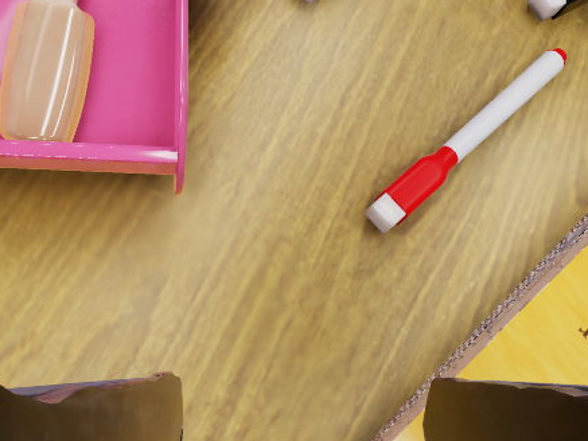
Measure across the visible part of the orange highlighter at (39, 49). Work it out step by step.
True span: about 2.6 cm
Edge pixels: (8, 45), (91, 57)
Span in pixels = sqrt((91 - 8)^2 + (57 - 45)^2) = 84 px
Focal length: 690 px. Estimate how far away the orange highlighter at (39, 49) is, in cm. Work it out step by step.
Distance = focal length * true span / span in pixels = 690 * 2.6 / 84 = 21.4 cm
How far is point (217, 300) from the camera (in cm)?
24.7
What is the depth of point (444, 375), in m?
0.240
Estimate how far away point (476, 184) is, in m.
0.273
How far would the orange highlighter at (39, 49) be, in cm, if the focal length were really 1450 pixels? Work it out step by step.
Distance = focal length * true span / span in pixels = 1450 * 2.6 / 84 = 44.9 cm
